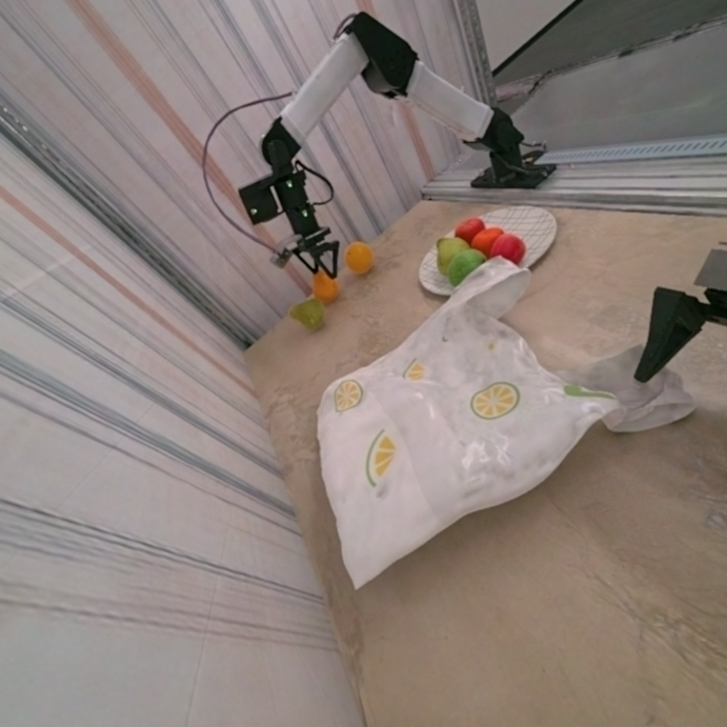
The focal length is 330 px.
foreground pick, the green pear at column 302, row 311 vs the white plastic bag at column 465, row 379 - The white plastic bag.
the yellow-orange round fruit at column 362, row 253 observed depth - 0.828 m.
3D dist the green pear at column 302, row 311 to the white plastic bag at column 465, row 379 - 0.454 m.
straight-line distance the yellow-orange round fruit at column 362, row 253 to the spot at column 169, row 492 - 0.686 m.
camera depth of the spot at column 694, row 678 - 0.230 m.
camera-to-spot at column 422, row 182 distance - 1.044 m.
